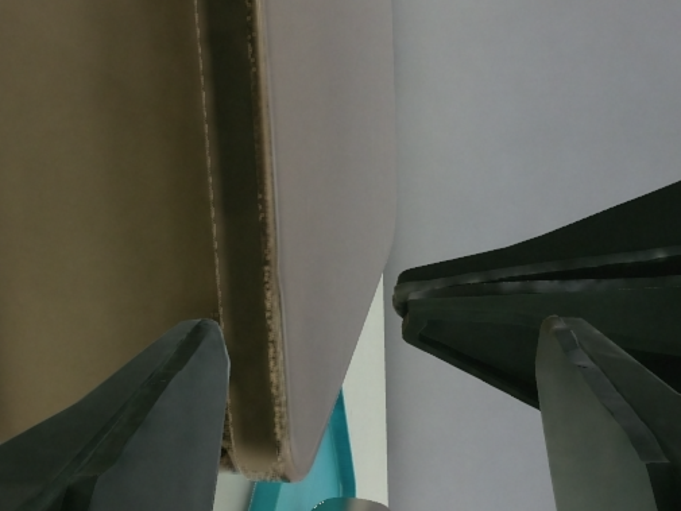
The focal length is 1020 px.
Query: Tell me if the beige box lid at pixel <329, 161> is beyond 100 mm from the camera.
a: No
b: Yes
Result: b
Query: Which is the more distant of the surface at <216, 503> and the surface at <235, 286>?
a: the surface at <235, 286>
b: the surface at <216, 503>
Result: b
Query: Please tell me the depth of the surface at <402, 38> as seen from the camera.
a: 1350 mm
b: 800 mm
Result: b
